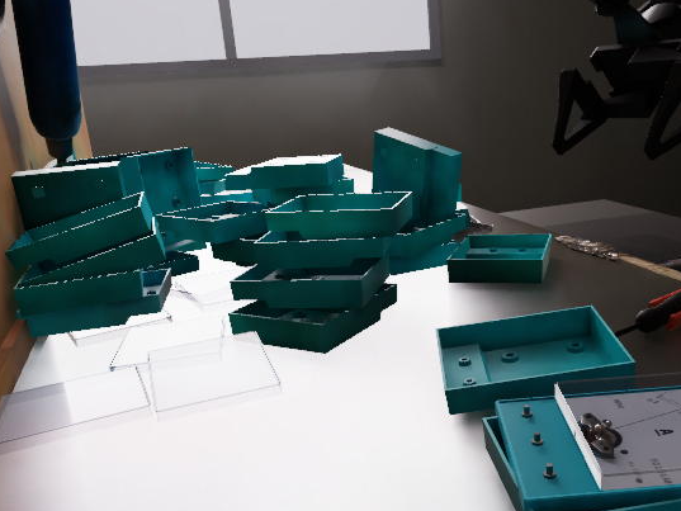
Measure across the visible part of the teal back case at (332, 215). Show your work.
Real size ≈ 13.5 cm
Opposite edges: (266, 218), (412, 213)
Size in the image = √((412 - 266)² + (218 - 213)²) = 146 px
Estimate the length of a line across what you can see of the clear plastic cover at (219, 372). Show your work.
Real size ≈ 8.1 cm
Opposite edges: (151, 387), (272, 362)
Size in the image = √((272 - 151)² + (387 - 362)²) = 124 px
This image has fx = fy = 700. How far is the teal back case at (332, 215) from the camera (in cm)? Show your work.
Distance = focal length × real size / size in the image = 700 × 13.5 / 146 = 64.7 cm
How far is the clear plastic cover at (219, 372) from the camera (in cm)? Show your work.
Distance = focal length × real size / size in the image = 700 × 8.1 / 124 = 45.7 cm
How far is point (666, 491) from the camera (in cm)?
29.2
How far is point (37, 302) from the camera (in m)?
0.577
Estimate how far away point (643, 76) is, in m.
0.619
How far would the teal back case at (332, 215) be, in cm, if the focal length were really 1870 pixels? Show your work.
Distance = focal length × real size / size in the image = 1870 × 13.5 / 146 = 172.9 cm
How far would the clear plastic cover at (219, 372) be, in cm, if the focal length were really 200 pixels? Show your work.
Distance = focal length × real size / size in the image = 200 × 8.1 / 124 = 13.1 cm
